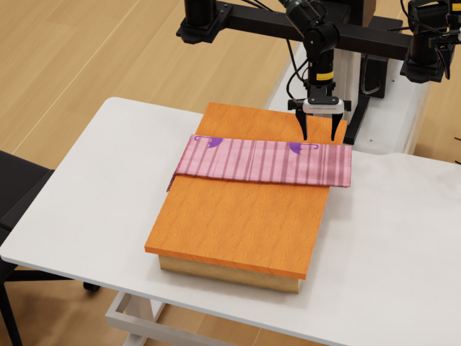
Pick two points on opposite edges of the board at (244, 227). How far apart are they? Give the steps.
Physical span ≈ 36.1 cm
Endpoints: (159, 212), (316, 240)
Span in the image = √((316 - 159)² + (240 - 212)²) = 159 px
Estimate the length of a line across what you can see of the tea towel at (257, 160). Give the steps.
Physical span ≈ 41.2 cm
Endpoints: (178, 163), (351, 158)
Span in the image = √((351 - 178)² + (163 - 158)²) = 173 px
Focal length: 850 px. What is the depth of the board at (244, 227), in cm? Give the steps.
Depth = focal length · physical span / span in the image = 850 · 36.1 / 159 = 193.0 cm
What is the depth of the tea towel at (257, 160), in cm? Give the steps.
Depth = focal length · physical span / span in the image = 850 · 41.2 / 173 = 202.4 cm
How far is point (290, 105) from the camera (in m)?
1.932
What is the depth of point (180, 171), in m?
2.000
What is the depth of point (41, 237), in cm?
201.6
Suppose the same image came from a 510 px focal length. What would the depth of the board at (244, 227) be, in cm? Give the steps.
Depth = focal length · physical span / span in the image = 510 · 36.1 / 159 = 115.8 cm
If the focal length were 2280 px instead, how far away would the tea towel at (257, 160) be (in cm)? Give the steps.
Depth = focal length · physical span / span in the image = 2280 · 41.2 / 173 = 543.0 cm
